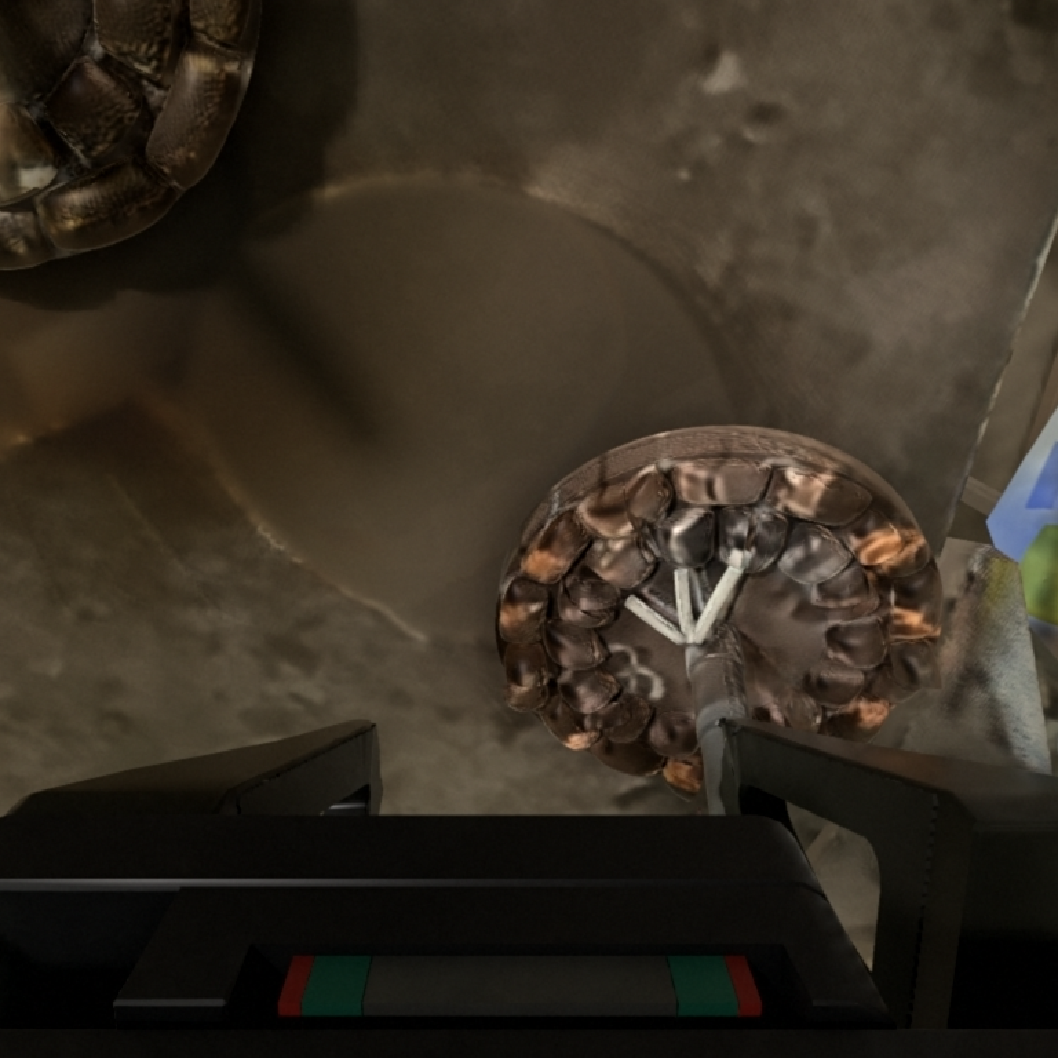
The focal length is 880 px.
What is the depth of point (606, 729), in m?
0.313
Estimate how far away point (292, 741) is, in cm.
11.4
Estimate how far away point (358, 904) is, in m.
0.060
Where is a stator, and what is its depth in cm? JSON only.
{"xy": [666, 557], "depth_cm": 26.0}
